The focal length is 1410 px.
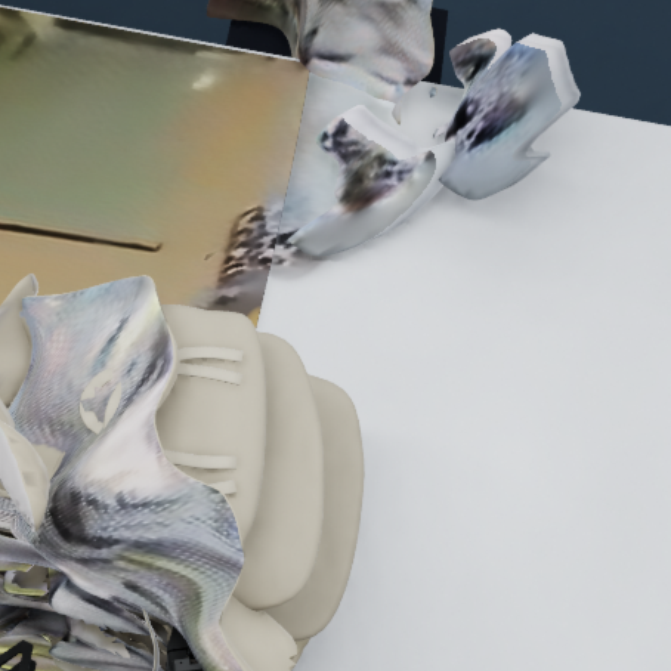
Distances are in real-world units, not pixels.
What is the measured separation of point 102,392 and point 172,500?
0.623 feet

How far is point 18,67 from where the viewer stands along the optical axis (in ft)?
7.560

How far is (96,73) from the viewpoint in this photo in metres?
2.319

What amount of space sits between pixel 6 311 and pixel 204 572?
1.351 ft

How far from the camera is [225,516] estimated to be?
4.769 feet

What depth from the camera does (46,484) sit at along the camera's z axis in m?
1.379

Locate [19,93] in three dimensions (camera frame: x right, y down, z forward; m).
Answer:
(-0.509, -0.390, 2.277)

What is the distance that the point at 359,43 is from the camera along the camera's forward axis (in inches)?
93.41

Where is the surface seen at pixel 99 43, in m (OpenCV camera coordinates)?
(-0.394, -0.488, 2.351)

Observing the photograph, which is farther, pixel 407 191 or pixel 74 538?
pixel 407 191

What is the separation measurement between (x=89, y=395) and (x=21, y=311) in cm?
16.2

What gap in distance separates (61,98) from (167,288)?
400mm

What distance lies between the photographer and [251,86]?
2346 millimetres

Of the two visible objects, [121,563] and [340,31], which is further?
[340,31]

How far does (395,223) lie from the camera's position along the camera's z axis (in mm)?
2217

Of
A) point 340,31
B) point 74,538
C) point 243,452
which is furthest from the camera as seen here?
point 340,31

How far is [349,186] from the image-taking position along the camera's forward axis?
222.7 centimetres
